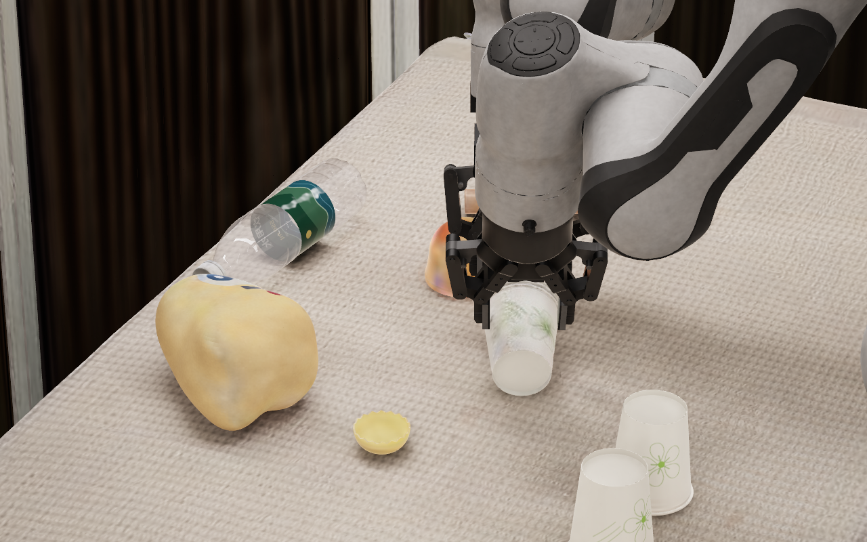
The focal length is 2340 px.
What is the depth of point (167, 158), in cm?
263.1
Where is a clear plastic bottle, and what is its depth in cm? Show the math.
Location: (264, 255)
Endpoints: (267, 199), (304, 251)
Apparent size = sqrt((304 - 267)^2 + (251 - 199)^2) = 64 px
Physical size: about 6.0 cm
Depth = focal length * physical size / apparent size = 2340 * 6.0 / 64 = 219.4 cm
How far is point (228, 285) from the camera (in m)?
2.024
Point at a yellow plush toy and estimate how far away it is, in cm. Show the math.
Location: (251, 374)
Endpoints: (208, 273), (271, 410)
Apparent size = sqrt((271 - 208)^2 + (410 - 273)^2) = 151 px
Physical size: about 13.8 cm
Depth = focal length * physical size / apparent size = 2340 * 13.8 / 151 = 213.9 cm
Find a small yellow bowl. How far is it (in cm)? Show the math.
Location: (382, 424)
Endpoints: (353, 432), (409, 432)
Apparent size = 409 - 353 = 56 px
Physical size: about 4.7 cm
Depth = focal length * physical size / apparent size = 2340 * 4.7 / 56 = 196.4 cm
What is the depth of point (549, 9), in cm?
187.2
